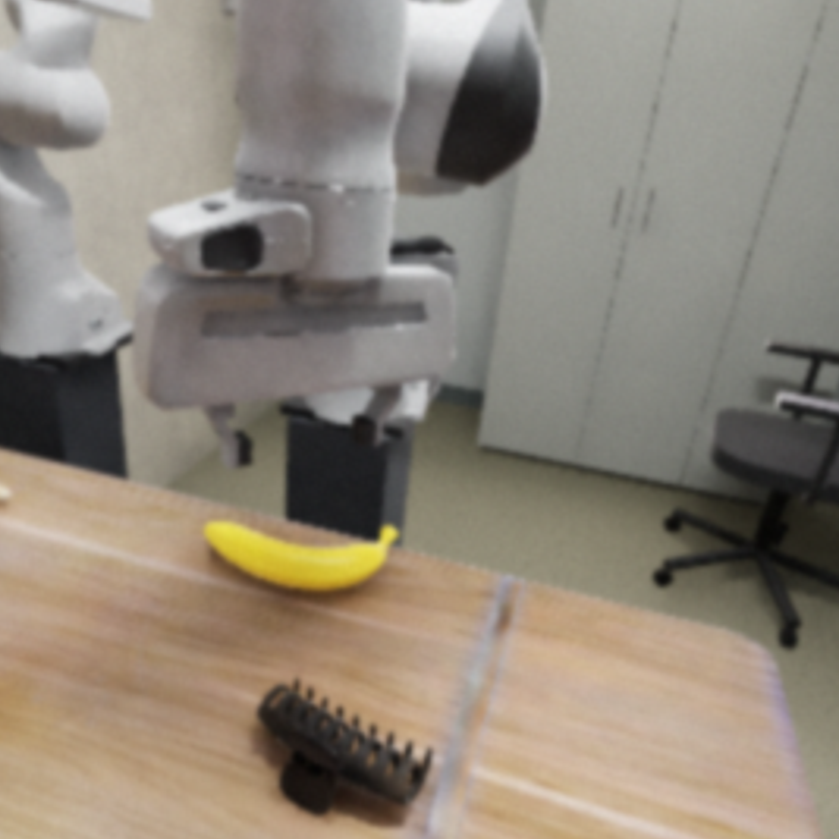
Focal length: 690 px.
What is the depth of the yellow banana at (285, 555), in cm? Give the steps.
Real span ≈ 13.6 cm
Opposite edges: (223, 553), (383, 559)
Span in the image = sqrt((383 - 223)^2 + (559 - 553)^2) = 160 px
Depth = focal length * real span / span in the image = 690 * 13.6 / 160 = 58.6 cm
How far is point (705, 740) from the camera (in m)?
0.479
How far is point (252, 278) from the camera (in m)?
0.361
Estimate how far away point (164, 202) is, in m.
2.111
